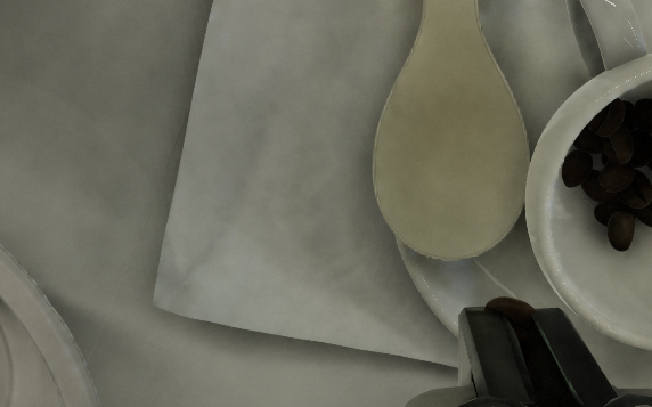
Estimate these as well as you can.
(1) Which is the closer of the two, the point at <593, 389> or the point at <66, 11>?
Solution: the point at <593, 389>
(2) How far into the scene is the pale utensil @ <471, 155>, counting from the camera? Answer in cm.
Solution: 21.8 centimeters
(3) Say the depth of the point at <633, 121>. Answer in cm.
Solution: 22.2 centimeters
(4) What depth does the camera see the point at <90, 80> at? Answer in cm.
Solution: 23.7 centimeters
